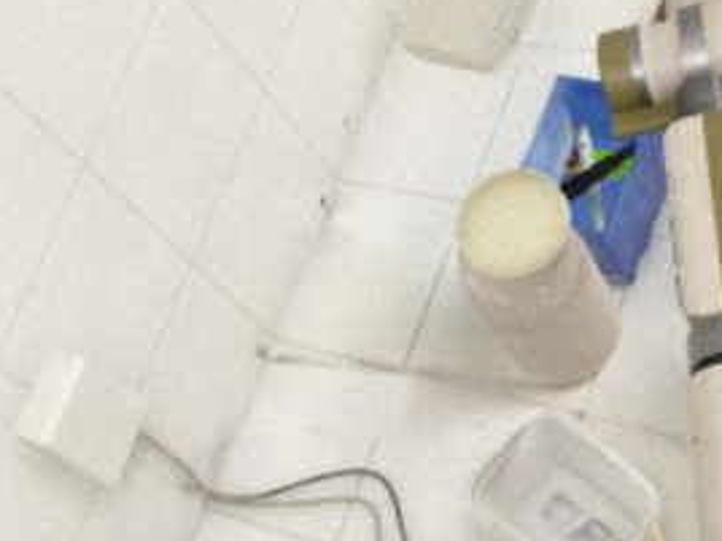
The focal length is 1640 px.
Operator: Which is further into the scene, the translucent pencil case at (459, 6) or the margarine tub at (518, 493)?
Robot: I'd go with the translucent pencil case.
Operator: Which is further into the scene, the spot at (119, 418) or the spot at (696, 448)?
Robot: I'd go with the spot at (119, 418).
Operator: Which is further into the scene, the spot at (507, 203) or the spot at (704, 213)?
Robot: I'd go with the spot at (507, 203).
